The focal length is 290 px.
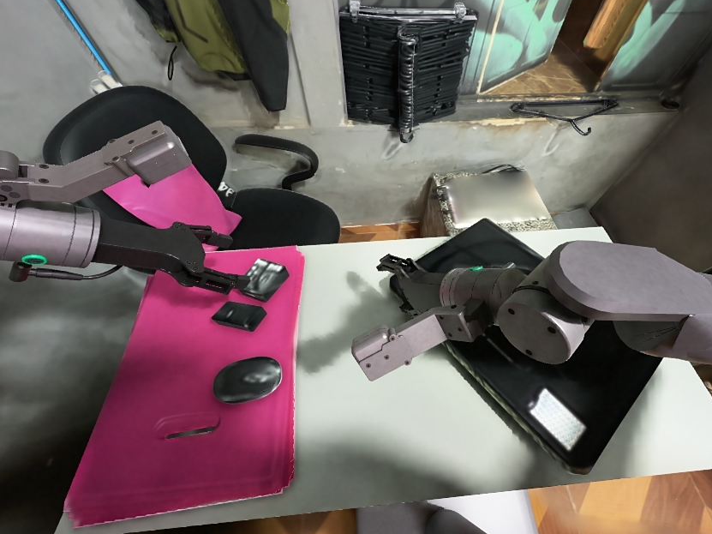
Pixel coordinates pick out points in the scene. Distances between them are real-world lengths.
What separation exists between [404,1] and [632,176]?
121.3 centimetres

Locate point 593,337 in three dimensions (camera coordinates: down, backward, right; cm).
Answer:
(10.4, -39.2, 35.5)

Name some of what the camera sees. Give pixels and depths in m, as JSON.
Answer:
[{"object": "jacket", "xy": [257, 27], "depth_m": 0.748}, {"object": "black rack", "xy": [457, 12], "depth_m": 0.794}, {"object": "black hanger", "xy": [618, 102], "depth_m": 1.002}, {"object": "black power adapters", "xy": [261, 275], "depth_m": 0.511}]

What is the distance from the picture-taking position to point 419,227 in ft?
5.07

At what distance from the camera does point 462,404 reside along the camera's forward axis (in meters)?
0.41

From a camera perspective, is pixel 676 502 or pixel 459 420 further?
pixel 676 502

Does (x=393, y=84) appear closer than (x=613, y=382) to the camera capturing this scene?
No

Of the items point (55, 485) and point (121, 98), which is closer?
point (55, 485)

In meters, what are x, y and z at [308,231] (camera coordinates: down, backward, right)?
(-0.133, -1.078, -0.163)

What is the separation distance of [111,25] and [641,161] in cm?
191.7

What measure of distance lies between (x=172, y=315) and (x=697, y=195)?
5.364ft

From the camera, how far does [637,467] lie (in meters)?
0.34

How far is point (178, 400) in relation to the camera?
44.4cm

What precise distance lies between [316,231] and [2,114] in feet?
2.42

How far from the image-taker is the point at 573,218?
1383mm

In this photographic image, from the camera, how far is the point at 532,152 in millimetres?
1130

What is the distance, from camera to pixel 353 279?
0.54m

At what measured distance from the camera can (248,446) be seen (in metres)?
0.40
